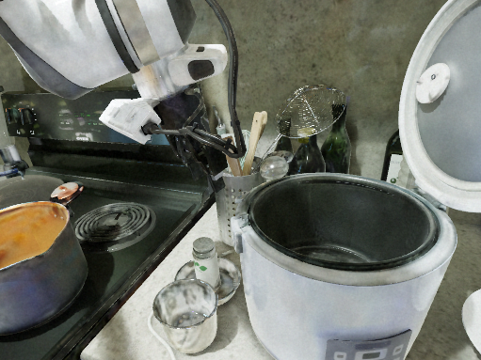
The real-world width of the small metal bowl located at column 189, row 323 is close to 10 cm.
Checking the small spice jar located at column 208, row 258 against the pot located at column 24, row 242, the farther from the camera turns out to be the pot.
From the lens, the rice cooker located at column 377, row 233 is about 51 cm away.
